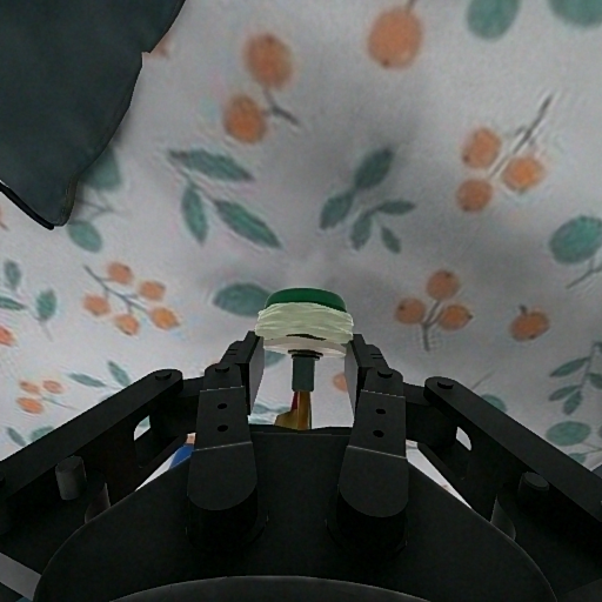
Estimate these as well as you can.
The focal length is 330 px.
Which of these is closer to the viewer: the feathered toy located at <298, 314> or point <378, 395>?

point <378, 395>

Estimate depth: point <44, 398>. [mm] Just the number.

285

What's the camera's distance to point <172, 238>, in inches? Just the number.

8.1

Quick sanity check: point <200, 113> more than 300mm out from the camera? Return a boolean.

False

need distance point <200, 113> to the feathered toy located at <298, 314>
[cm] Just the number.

12.2

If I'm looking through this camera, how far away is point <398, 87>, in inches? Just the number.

6.3

